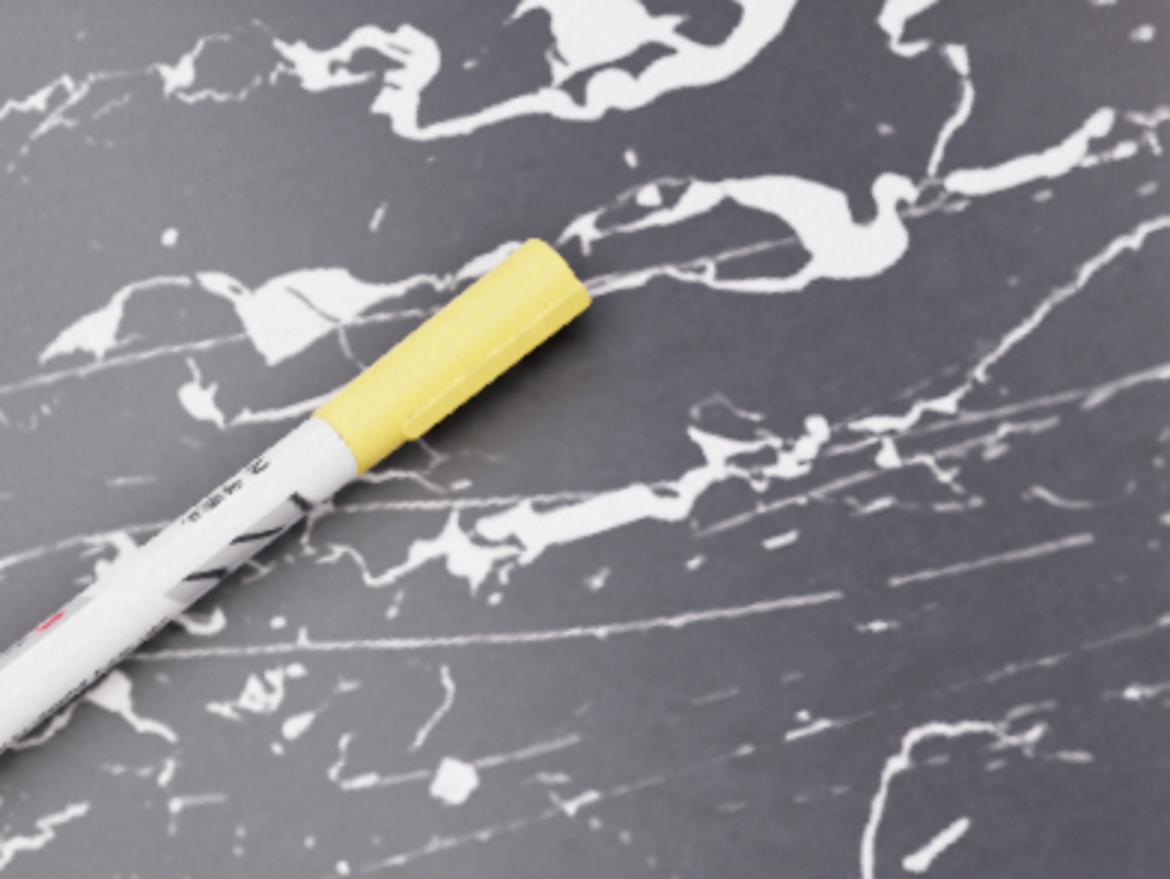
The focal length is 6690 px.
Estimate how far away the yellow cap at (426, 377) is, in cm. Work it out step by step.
Actual size ≈ 4.0 cm
Opposite edges: (345, 443), (567, 265)
Apparent size = sqrt((567 - 345)^2 + (443 - 265)^2) = 285 px
Distance from the camera = focal length * actual size / apparent size = 6690 * 4.0 / 285 = 93.9 cm
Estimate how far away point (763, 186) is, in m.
0.935
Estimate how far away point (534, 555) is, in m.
0.909
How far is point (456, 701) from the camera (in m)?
0.899
